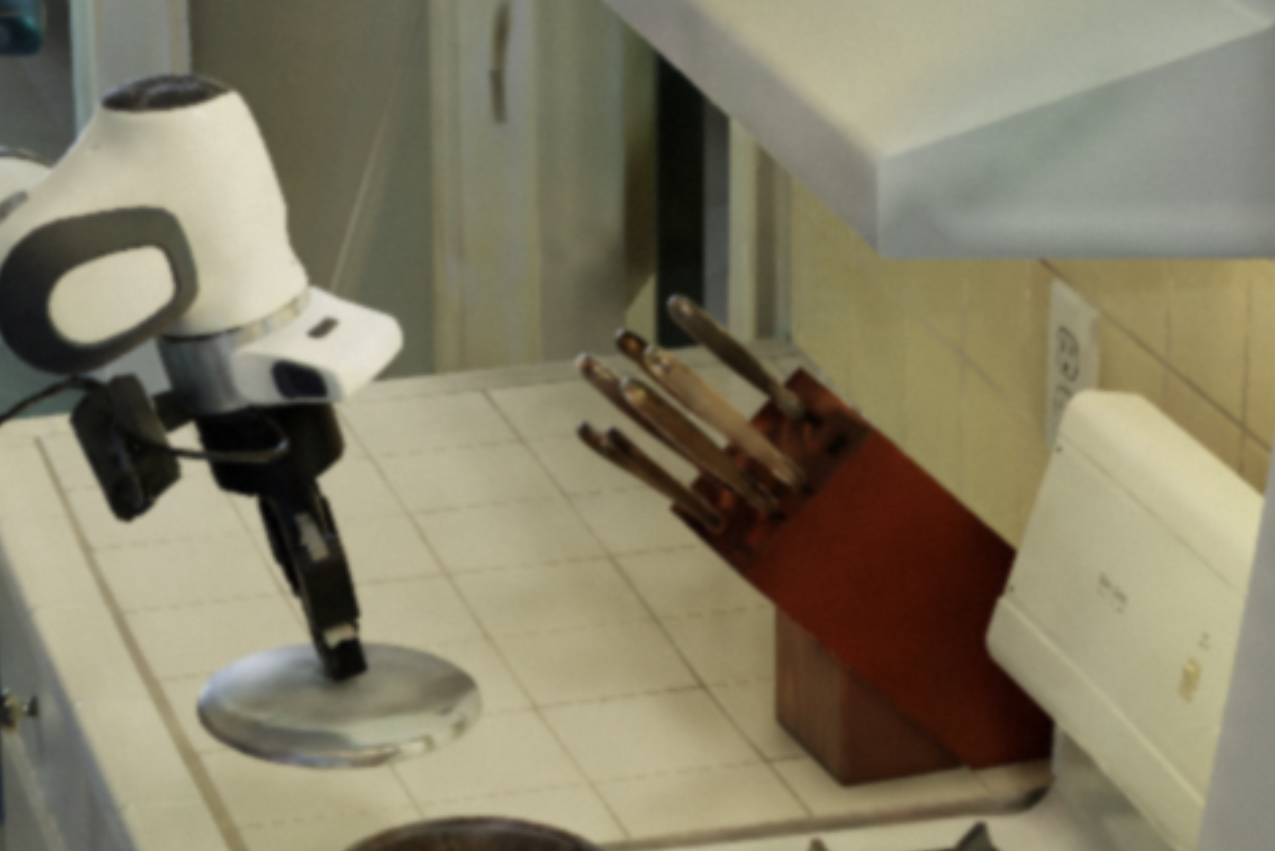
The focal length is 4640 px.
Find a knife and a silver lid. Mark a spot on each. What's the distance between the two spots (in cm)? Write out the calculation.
Knife: pixel (692, 384), depth ≈ 263.3 cm
Silver lid: pixel (314, 711), depth ≈ 256.9 cm
Gap in the image plane ≈ 28.2 cm
Depth gap = 263.3 - 256.9 = 6.4 cm
Distance = sqrt(gap in the image plane^2 + depth gap^2) = sqrt(28.2^2 + 6.4^2) = 28.9 cm
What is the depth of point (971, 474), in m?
3.101
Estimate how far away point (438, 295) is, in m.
4.429
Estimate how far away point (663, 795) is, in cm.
274.5
